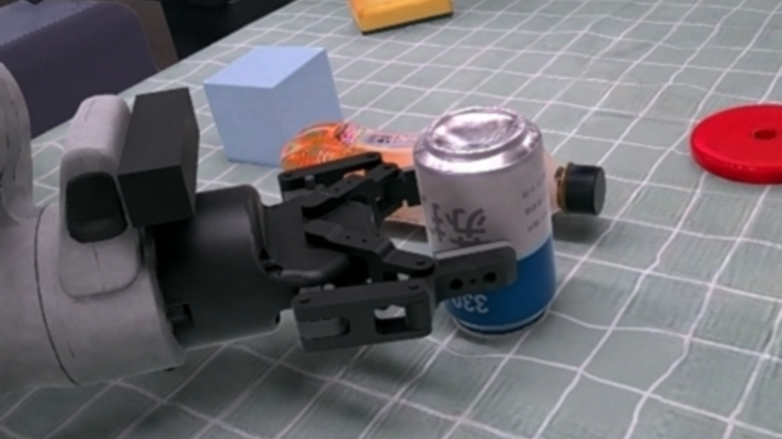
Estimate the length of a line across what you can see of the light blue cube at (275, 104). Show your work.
Actual size ≈ 9.5 cm
Edges: (216, 124), (334, 85)
Apparent size = √((334 - 216)² + (124 - 85)²) = 124 px
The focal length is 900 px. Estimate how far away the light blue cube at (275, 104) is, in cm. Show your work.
Depth = focal length · actual size / apparent size = 900 · 9.5 / 124 = 69.0 cm
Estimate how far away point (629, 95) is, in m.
0.708
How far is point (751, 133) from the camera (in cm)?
60.5
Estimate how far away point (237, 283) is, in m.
0.408
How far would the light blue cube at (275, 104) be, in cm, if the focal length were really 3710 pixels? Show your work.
Depth = focal length · actual size / apparent size = 3710 · 9.5 / 124 = 284.2 cm
